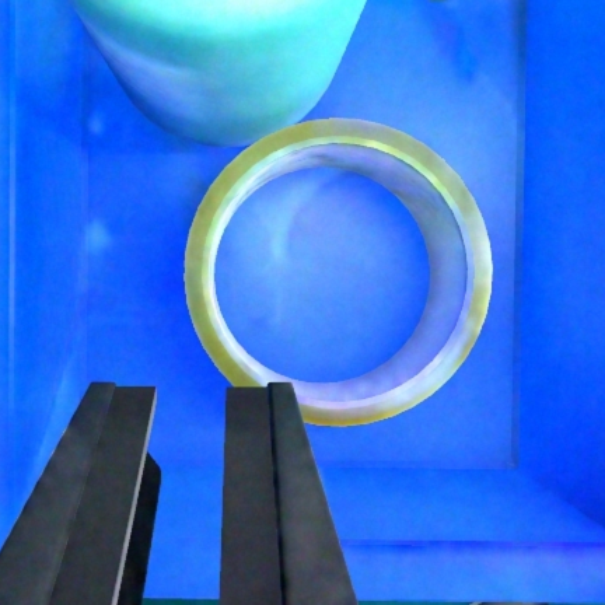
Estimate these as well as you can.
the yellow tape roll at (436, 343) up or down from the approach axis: down
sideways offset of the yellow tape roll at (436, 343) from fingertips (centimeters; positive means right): 7
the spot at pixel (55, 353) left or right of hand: left
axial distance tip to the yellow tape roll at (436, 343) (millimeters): 80
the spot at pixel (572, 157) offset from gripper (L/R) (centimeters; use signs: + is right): 11
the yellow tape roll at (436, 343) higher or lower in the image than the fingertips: higher
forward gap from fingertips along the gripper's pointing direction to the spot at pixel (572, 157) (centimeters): 10
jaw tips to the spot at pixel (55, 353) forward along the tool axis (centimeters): 8
